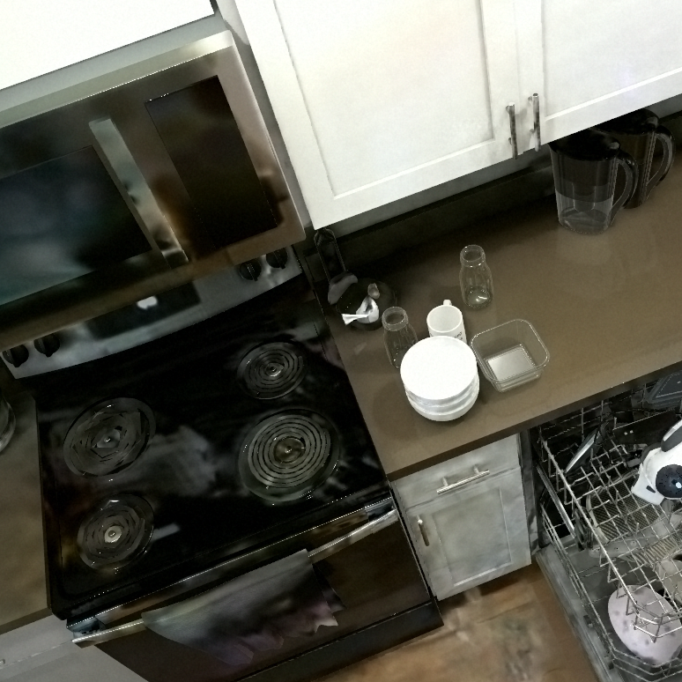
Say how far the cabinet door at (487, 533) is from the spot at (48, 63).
154 centimetres
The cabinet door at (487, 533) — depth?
219 centimetres
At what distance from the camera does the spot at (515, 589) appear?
249 centimetres
